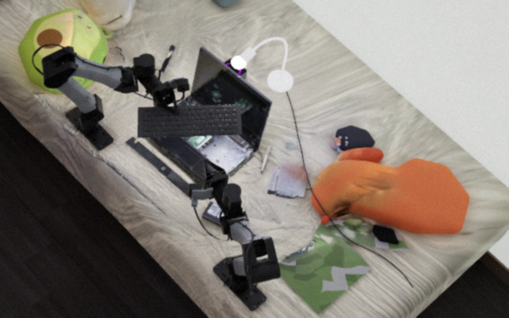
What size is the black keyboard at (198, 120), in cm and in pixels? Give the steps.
Actual size ≈ 34.0 cm
Edges: (137, 122), (240, 119)
Size in the image = sqrt((240 - 137)^2 + (122 - 119)^2) = 103 px
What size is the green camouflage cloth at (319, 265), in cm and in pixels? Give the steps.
Actual size ≈ 20.9 cm
Edges: (302, 247), (344, 291)
Size in the image = sqrt((344 - 302)^2 + (291 - 247)^2) = 61 px
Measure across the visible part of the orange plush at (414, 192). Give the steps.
Actual size ≈ 54.9 cm
Edges: (314, 183), (469, 197)
Size in the image = sqrt((469 - 314)^2 + (197 - 183)^2) = 156 px
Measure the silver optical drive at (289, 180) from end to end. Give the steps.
Actual size ≈ 12.9 cm
Edges: (271, 176), (306, 184)
Size in the image = sqrt((306 - 271)^2 + (184 - 176)^2) = 36 px
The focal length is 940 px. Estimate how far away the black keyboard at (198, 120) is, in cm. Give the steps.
Depth = focal length * actual size / size in the image = 940 * 34.0 / 103 = 310.3 cm
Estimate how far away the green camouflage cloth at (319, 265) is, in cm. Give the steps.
Depth = focal length * actual size / size in the image = 940 * 20.9 / 61 = 322.1 cm
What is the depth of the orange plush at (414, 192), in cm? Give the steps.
Depth = focal length * actual size / size in the image = 940 * 54.9 / 156 = 330.8 cm
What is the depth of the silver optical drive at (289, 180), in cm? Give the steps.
Depth = focal length * actual size / size in the image = 940 * 12.9 / 36 = 336.8 cm
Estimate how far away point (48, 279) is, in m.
3.547
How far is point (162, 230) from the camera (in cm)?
319.0
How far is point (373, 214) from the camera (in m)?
3.237
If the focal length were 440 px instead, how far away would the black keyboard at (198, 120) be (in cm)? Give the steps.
Depth = focal length * actual size / size in the image = 440 * 34.0 / 103 = 145.2 cm
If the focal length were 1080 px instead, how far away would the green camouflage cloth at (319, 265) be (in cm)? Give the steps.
Depth = focal length * actual size / size in the image = 1080 * 20.9 / 61 = 370.0 cm
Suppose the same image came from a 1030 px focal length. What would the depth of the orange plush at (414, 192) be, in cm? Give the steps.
Depth = focal length * actual size / size in the image = 1030 * 54.9 / 156 = 362.5 cm
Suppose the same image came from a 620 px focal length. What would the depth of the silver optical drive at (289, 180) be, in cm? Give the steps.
Depth = focal length * actual size / size in the image = 620 * 12.9 / 36 = 222.2 cm
